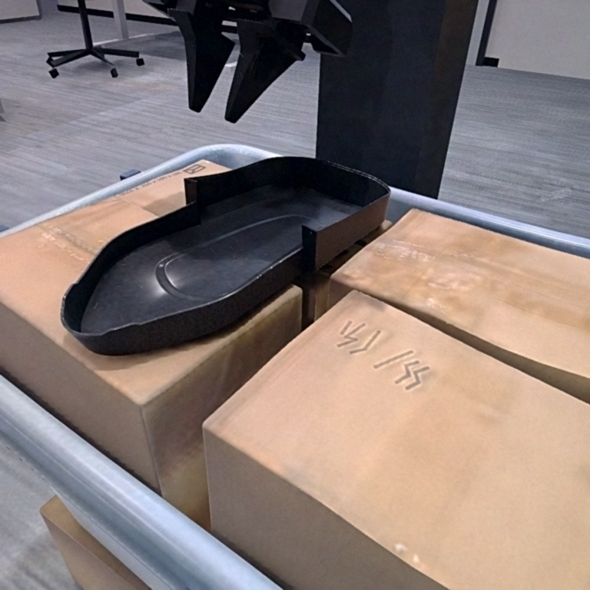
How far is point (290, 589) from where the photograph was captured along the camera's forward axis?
1.100 ft

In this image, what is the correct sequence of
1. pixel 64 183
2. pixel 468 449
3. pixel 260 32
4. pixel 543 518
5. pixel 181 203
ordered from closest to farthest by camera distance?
1. pixel 543 518
2. pixel 468 449
3. pixel 260 32
4. pixel 181 203
5. pixel 64 183

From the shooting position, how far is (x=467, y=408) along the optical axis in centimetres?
30.6

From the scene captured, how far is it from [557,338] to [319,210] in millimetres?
264

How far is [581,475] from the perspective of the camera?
0.28 meters

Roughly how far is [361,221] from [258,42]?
0.535 feet

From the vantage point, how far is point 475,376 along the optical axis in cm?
32.8

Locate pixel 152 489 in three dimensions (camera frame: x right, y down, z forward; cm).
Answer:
(-10.2, 14.0, 35.9)

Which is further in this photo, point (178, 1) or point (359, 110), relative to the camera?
point (359, 110)

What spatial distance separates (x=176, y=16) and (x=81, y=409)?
1.055 ft

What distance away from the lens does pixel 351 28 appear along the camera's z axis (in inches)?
14.74

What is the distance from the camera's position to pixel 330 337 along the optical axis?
34.4 centimetres

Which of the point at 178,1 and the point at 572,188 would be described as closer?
the point at 178,1

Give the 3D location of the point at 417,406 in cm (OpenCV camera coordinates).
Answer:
(7.4, 6.7, 30.3)

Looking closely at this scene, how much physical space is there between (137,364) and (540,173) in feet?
6.93

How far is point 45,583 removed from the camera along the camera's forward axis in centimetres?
72.0

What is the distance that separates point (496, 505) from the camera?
0.26 m
